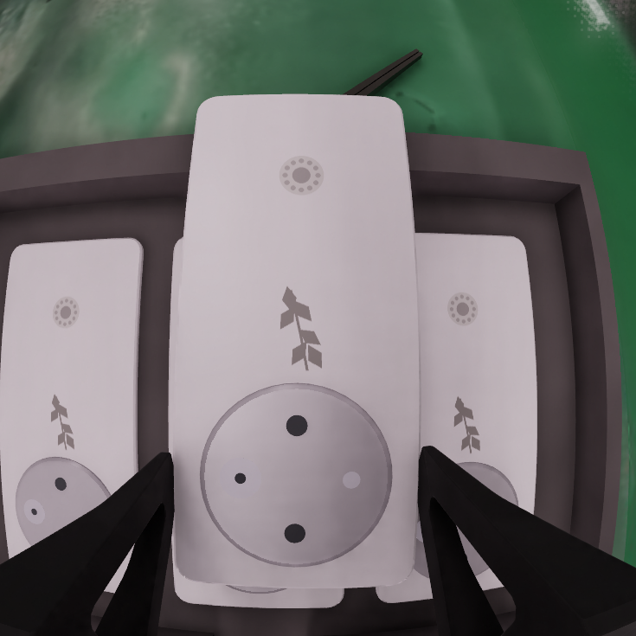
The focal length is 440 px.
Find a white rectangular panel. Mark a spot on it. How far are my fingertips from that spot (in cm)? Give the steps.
Where the fingertips would meet: pixel (295, 469), depth ≈ 11.9 cm
White rectangular panel: pixel (328, 444), depth ≈ 11.7 cm
Forward = object depth - fingertip depth = 11.7 - 11.9 = -0.2 cm
Right of the fingertips ≈ 0.9 cm
Down from the fingertips ≈ -0.8 cm
Distance = √(forward² + right² + down²) = √((-0.2)² + 0.9² + (-0.8)²) = 1.2 cm
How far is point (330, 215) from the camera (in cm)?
13.2
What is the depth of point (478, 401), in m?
0.168
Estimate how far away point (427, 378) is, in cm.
17.0
